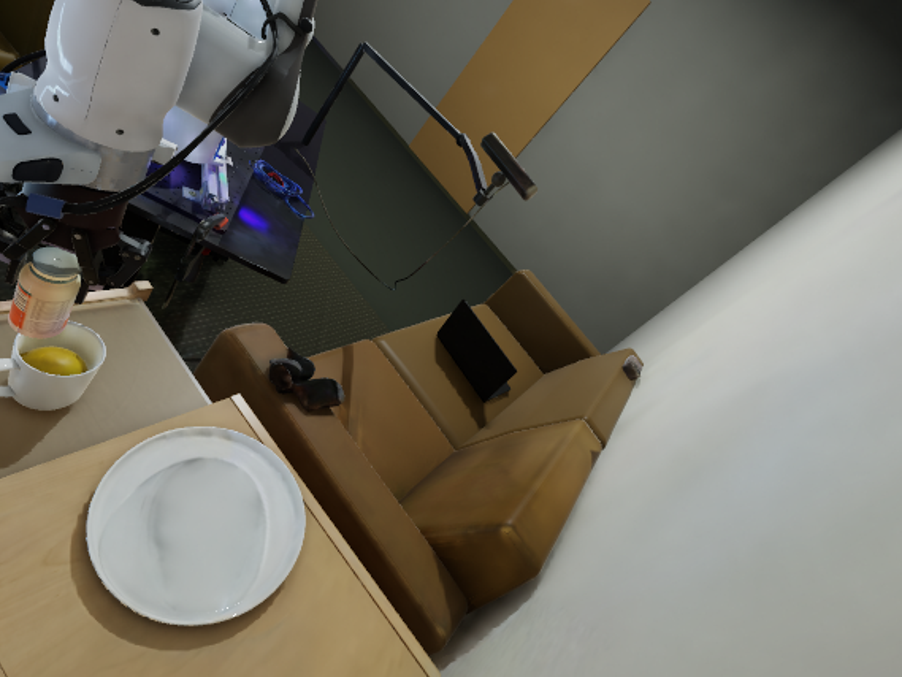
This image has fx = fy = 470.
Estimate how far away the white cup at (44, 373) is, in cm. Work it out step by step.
True size ≈ 10.8 cm
Edges: (16, 338), (69, 404)
Apparent size = √((69 - 16)² + (404 - 338)²) = 85 px
Distance from the camera = focal length · true size / apparent size = 470 · 10.8 / 85 = 59.7 cm
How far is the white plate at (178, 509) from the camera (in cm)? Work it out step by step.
True size ≈ 26.1 cm
Edges: (151, 437), (240, 615)
Apparent size = √((240 - 151)² + (615 - 437)²) = 199 px
Distance from the camera = focal length · true size / apparent size = 470 · 26.1 / 199 = 61.6 cm
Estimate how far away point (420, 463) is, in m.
1.359
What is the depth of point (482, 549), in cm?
85.0
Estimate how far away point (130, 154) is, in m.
0.397
